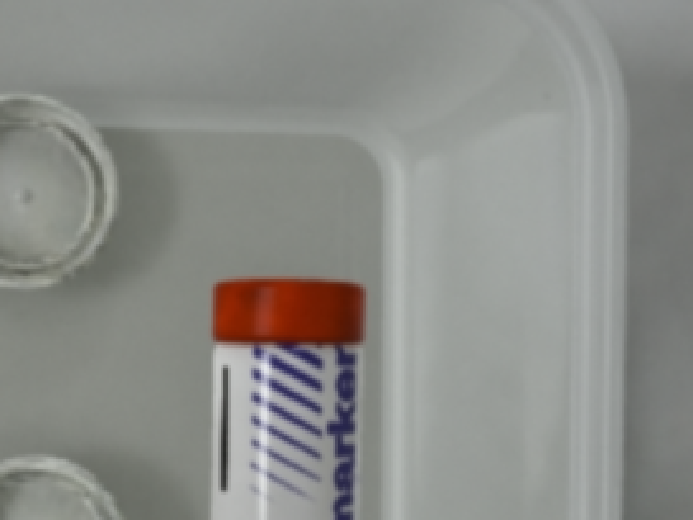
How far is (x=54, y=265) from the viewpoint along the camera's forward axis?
0.187 m

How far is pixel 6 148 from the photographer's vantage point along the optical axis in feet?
0.611

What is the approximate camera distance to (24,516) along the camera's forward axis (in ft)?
0.601

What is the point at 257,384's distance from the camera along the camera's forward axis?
128 millimetres

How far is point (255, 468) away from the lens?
12.7 centimetres

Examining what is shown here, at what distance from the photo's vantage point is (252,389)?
0.421ft

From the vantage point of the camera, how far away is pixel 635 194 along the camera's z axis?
0.224 meters

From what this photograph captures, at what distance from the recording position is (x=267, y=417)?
12.7 cm

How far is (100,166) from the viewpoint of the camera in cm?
18.8
